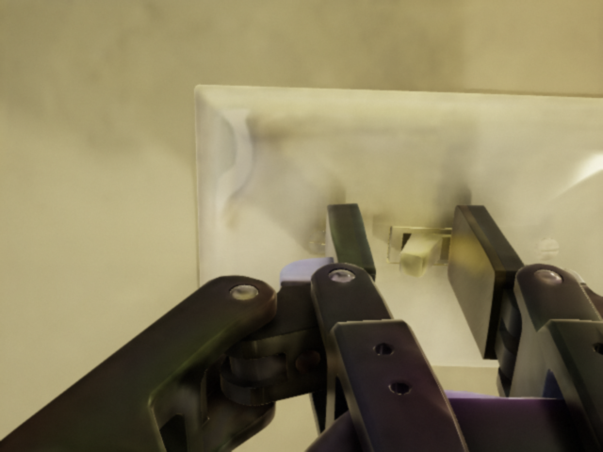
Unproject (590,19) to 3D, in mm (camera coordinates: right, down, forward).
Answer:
(69, -49, 156)

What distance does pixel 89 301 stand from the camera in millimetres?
187

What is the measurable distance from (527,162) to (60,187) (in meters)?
0.121

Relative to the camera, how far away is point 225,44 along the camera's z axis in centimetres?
15.9

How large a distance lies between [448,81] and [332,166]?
3.6cm

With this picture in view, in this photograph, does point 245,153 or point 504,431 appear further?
point 245,153

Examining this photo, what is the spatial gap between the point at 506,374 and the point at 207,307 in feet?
0.200

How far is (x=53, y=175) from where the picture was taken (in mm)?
172

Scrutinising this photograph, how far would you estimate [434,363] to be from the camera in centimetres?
18.9

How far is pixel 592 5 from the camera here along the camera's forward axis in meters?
0.155

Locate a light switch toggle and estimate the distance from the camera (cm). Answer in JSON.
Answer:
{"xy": [432, 248], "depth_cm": 16.6}

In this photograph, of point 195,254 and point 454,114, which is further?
point 195,254

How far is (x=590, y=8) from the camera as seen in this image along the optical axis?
0.509ft

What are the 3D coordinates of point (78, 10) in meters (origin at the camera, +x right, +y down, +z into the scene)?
(-0.053, -0.051, 0.156)

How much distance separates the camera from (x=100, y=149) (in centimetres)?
16.9

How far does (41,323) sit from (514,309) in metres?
0.134

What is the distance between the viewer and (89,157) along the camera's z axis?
0.559ft

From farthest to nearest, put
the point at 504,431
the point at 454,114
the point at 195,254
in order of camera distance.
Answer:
the point at 195,254 > the point at 454,114 > the point at 504,431
